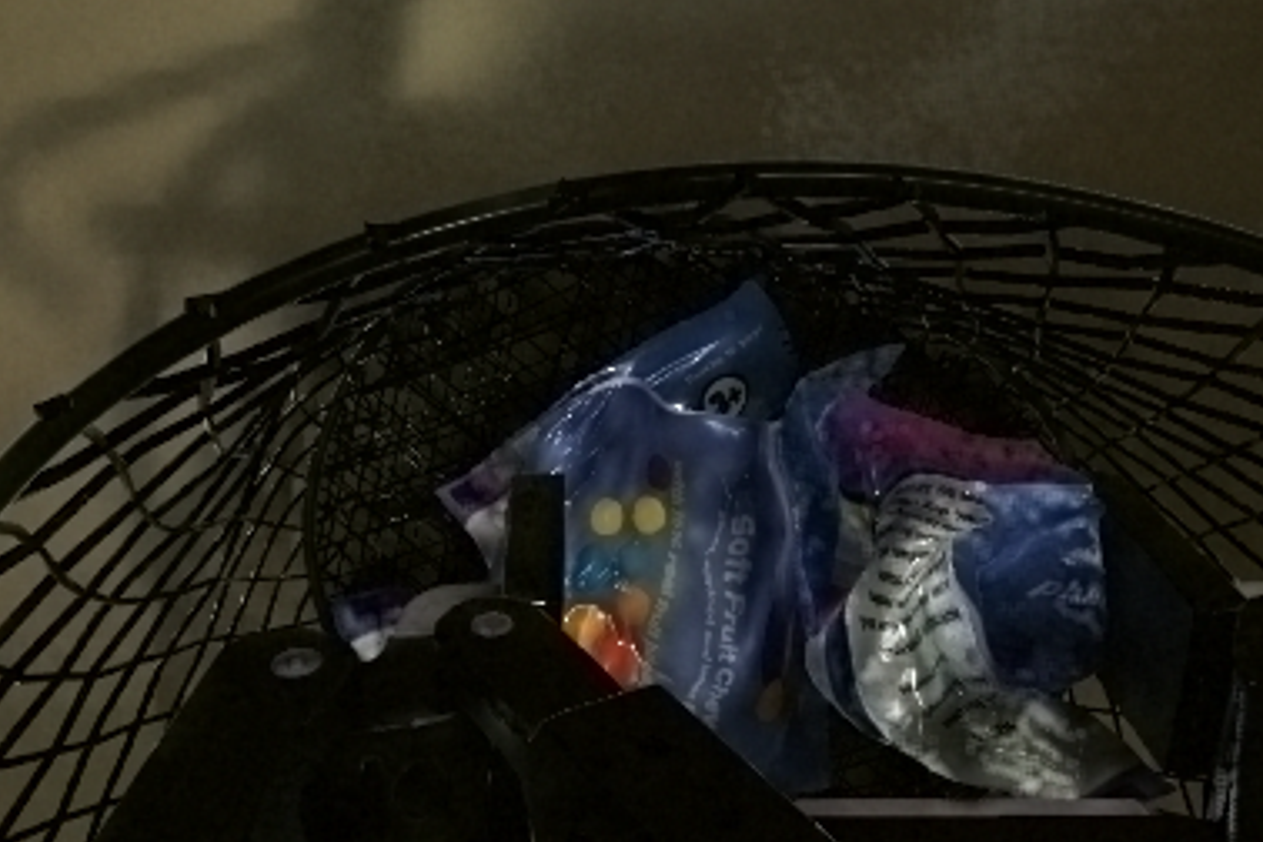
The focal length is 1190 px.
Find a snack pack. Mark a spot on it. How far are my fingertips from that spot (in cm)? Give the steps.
Where the fingertips would meet: at (799, 516), depth ≈ 17.1 cm
Snack pack: at (897, 526), depth ≈ 15.1 cm
Forward = object depth − fingertip depth = 15.1 − 17.1 = -2.0 cm
Right of the fingertips ≈ 0.9 cm
Down from the fingertips ≈ -0.1 cm
Straight-line distance = √(forward² + right² + down²) = √((-2.0)² + 0.9² + (-0.1)²) = 2.2 cm
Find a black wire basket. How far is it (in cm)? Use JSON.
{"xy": [486, 232], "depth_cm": 9.4}
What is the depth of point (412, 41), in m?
0.20
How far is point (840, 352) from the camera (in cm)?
21.3
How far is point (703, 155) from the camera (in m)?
0.20
